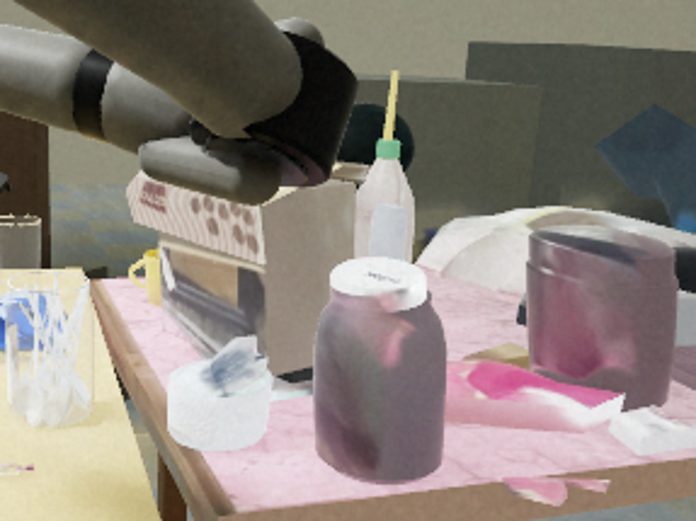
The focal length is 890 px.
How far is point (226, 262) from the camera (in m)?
1.083
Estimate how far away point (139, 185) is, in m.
1.150
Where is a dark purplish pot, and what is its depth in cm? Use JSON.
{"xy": [588, 282], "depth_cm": 105.5}
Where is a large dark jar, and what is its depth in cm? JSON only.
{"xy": [391, 359], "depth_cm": 84.6}
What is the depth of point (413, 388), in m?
0.857
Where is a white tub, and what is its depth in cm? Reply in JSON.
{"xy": [241, 410], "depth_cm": 93.2}
